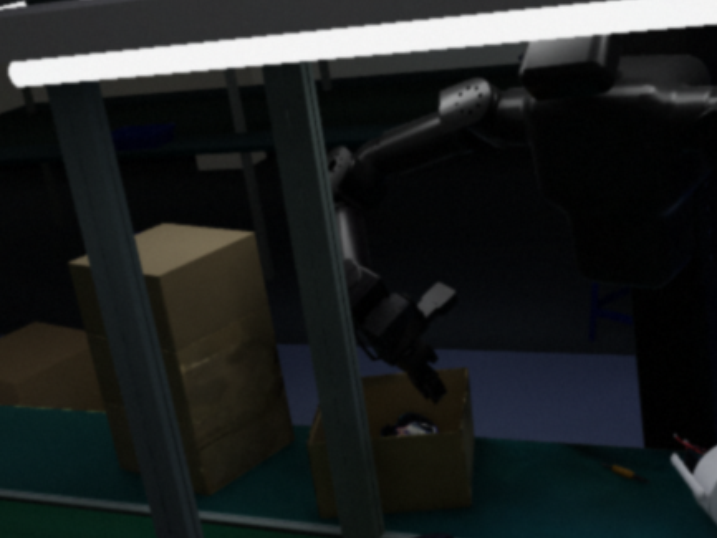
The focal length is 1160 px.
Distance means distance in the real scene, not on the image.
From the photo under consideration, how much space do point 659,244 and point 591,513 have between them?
0.48 metres

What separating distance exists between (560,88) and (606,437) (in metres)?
2.31

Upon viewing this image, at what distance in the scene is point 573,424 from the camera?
4.00 metres

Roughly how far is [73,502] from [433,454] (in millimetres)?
776

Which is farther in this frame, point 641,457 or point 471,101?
point 641,457

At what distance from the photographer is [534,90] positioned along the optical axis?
5.931 ft

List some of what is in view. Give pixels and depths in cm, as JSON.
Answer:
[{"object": "brown cardboard box", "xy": [270, 426], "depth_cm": 238.9}]

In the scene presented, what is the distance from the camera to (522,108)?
76.47 inches

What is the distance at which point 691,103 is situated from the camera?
5.757 feet

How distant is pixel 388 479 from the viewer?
2081 mm

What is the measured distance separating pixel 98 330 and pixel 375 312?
644 mm

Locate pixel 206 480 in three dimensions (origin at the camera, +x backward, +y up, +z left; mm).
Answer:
(-2266, -415, 298)

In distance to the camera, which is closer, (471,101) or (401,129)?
(471,101)

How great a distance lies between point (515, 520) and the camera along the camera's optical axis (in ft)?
6.62

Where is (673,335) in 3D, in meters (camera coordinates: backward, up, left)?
(-2.135, -0.123, -0.583)

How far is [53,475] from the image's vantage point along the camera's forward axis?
2476mm

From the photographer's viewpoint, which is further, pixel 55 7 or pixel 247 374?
pixel 247 374

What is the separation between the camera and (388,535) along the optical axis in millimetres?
2032
